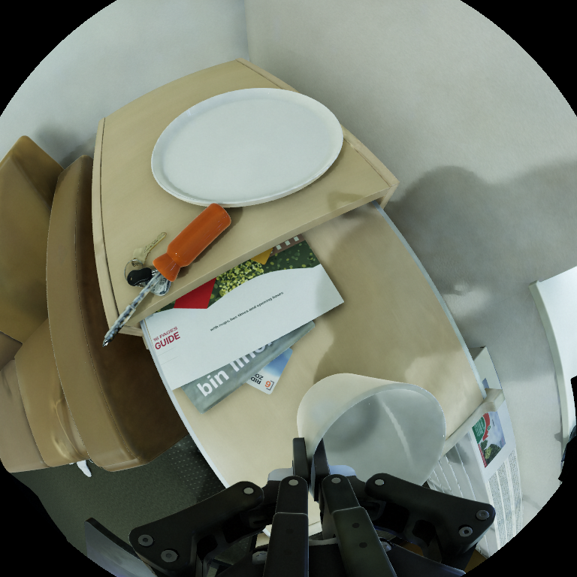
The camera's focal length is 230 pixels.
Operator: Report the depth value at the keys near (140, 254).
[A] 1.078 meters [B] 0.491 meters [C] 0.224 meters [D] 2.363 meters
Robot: C
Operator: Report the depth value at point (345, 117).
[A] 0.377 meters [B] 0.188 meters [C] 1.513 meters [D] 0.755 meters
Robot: A
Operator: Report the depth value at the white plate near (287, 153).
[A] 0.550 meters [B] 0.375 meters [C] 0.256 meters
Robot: C
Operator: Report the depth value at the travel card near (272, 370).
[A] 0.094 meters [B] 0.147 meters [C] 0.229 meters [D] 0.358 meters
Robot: C
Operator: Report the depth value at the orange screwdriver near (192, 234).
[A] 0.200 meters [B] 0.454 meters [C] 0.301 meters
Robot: A
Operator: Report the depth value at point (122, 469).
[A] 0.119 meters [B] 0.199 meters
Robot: B
